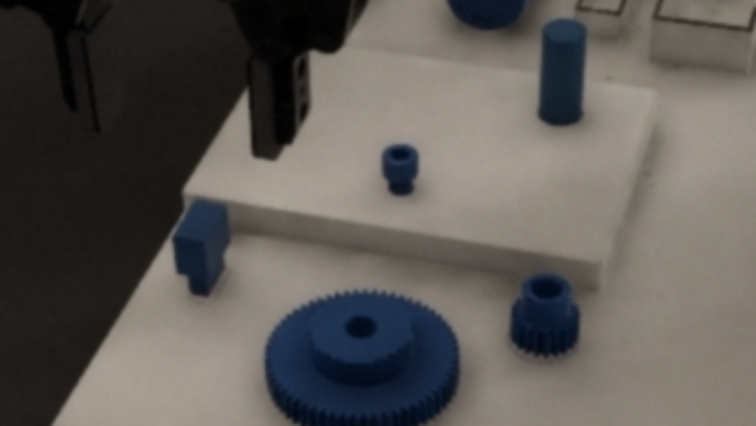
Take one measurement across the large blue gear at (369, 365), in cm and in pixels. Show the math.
Real size ≈ 6.2 cm
Edges: (265, 365), (460, 365)
Size in pixels = 460 - 265 = 195 px
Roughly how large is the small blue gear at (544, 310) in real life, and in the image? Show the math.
Real size ≈ 2.6 cm
Edges: (544, 274), (544, 356)
Size in pixels = 356 - 274 = 82 px
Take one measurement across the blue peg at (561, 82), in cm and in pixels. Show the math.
Real size ≈ 3.9 cm
Edges: (559, 125), (565, 18)
Size in pixels = √((565 - 559)² + (125 - 18)²) = 107 px
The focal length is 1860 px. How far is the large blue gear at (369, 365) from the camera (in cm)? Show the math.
Distance from the camera = focal length · real size / size in pixels = 1860 · 6.2 / 195 = 59.1 cm
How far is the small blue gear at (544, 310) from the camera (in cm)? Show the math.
Distance from the camera = focal length · real size / size in pixels = 1860 · 2.6 / 82 = 59.0 cm
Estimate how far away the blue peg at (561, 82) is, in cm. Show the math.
Distance from the camera = focal length · real size / size in pixels = 1860 · 3.9 / 107 = 67.8 cm
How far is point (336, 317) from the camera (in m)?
0.595
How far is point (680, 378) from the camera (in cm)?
59.3
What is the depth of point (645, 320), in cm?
61.5
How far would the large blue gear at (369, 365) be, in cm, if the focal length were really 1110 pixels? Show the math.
Distance from the camera = focal length · real size / size in pixels = 1110 · 6.2 / 195 = 35.3 cm
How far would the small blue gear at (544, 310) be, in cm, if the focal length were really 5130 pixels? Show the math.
Distance from the camera = focal length · real size / size in pixels = 5130 · 2.6 / 82 = 162.7 cm
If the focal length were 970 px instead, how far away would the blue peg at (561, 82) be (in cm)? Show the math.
Distance from the camera = focal length · real size / size in pixels = 970 · 3.9 / 107 = 35.4 cm
